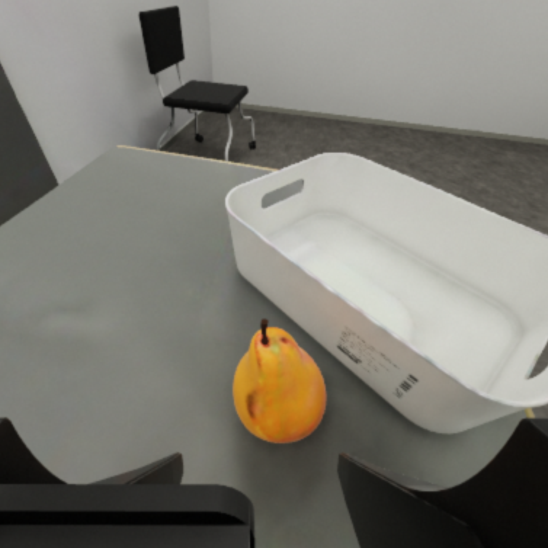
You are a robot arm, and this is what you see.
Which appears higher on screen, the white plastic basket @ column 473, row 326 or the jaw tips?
the white plastic basket @ column 473, row 326
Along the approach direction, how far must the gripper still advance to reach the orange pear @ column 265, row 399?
roughly 5.1 cm
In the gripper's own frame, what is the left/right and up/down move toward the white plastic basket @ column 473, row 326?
right by 22.3 cm, down by 2.2 cm
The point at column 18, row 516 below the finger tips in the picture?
yes
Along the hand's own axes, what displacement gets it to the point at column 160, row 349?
left by 9.3 cm, down by 2.8 cm, forward by 13.6 cm
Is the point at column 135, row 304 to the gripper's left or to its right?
left
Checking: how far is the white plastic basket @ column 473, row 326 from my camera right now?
roughly 30.9 cm
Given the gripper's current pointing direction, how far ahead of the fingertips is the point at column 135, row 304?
roughly 18.1 cm
